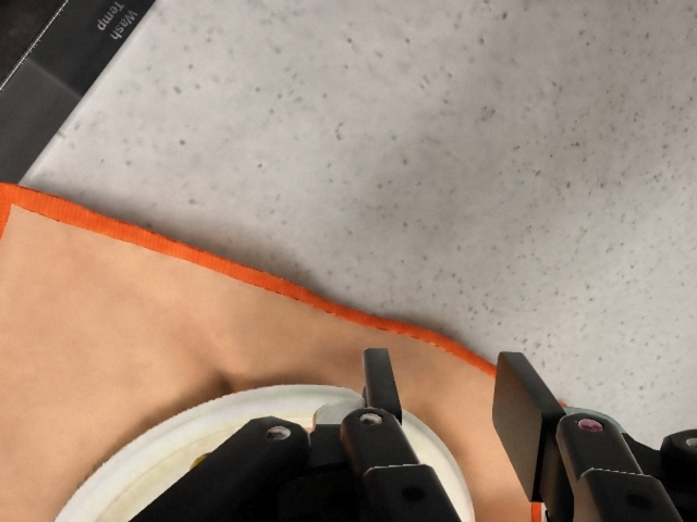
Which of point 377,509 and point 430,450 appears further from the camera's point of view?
point 430,450

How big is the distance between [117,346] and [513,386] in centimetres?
13.1

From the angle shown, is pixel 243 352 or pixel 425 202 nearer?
pixel 243 352

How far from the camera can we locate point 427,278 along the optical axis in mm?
249

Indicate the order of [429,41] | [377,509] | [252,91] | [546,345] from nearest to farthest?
[377,509]
[252,91]
[429,41]
[546,345]

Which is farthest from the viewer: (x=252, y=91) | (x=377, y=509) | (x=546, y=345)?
(x=546, y=345)

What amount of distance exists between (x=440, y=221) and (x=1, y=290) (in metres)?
0.158

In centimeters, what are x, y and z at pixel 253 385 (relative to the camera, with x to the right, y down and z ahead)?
(-3.4, 4.5, 21.8)

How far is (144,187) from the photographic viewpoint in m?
0.199

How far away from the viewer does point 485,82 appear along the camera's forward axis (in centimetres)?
24.0

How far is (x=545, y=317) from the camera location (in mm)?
278

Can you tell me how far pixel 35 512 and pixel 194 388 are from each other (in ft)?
0.215

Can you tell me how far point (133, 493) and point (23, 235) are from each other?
0.308 ft

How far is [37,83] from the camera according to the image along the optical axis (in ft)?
0.769

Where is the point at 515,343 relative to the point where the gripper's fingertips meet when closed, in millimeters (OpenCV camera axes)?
(49, 3, 104)

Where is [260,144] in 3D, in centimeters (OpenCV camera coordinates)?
(-3.0, -4.1, 21.1)

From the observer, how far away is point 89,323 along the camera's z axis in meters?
0.201

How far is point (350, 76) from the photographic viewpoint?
0.218 metres

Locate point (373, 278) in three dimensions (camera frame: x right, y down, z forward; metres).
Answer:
(0.010, 0.007, 0.240)

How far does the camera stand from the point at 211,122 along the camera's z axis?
0.665 feet

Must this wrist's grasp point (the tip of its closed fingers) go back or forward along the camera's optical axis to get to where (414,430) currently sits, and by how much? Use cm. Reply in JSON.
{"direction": "forward", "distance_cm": 6.4}

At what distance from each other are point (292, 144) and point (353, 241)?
0.145ft

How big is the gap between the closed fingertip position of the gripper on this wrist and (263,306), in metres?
0.069

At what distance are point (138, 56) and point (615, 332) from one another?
242 mm

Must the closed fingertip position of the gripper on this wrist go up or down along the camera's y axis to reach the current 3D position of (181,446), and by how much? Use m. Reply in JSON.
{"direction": "down", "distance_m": 0.029}

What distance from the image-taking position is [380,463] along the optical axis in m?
0.108

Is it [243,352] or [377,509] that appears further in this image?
[243,352]
